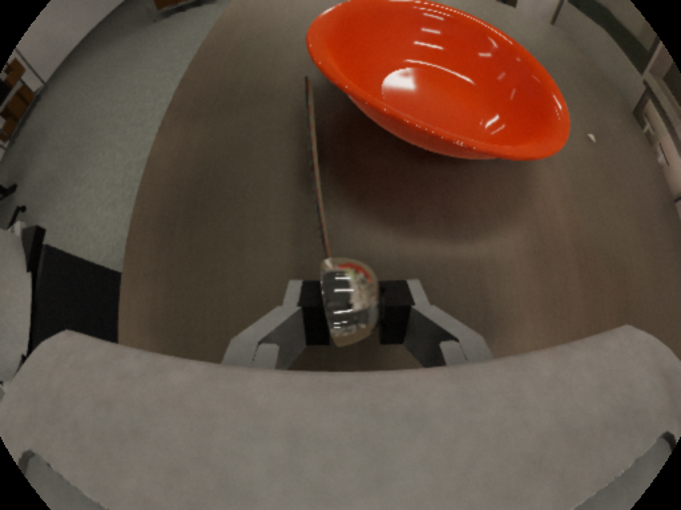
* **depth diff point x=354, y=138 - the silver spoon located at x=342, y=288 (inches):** 3.4
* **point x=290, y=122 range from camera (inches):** 6.5
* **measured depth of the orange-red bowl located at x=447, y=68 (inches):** 6.6
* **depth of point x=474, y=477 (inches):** 1.1
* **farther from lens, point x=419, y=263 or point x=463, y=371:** point x=419, y=263
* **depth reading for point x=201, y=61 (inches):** 7.5
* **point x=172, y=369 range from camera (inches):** 1.8
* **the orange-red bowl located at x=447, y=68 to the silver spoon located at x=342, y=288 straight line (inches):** 8.2
